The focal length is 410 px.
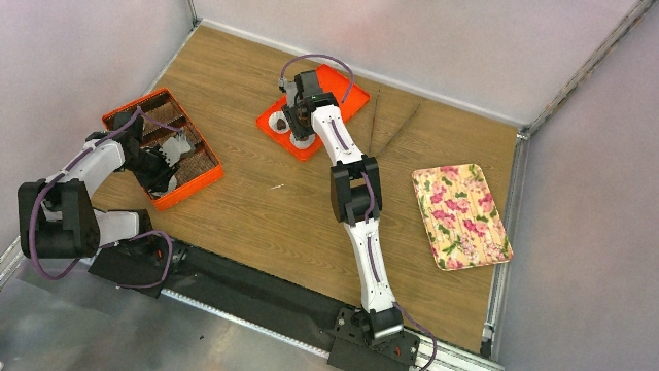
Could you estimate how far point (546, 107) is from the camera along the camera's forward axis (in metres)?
1.226

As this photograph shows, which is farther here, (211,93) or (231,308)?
(211,93)

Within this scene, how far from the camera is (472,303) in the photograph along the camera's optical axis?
1.037 meters

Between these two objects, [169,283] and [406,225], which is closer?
[169,283]

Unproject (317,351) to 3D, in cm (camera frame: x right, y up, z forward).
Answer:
(-2.8, -38.7, 95.7)

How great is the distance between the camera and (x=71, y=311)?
3.156ft

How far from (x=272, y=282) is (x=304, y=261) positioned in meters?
0.097

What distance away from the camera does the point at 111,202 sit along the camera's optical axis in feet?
3.570

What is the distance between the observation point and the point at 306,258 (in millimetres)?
1058

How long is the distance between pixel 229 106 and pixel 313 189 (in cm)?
37.8

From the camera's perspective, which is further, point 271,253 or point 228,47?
point 228,47

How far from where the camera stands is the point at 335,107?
2.950ft

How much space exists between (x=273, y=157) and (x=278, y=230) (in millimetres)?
225

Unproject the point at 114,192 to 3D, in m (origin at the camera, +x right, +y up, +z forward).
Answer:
(-0.576, -0.018, 1.102)

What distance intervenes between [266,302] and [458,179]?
2.091 feet

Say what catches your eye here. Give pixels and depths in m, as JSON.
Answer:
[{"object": "orange box", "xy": [162, 206], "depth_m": 1.069}, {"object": "pink flower patterned tray", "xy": [464, 195], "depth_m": 1.169}]

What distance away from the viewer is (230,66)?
132.6 cm

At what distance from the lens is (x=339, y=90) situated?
1.314m
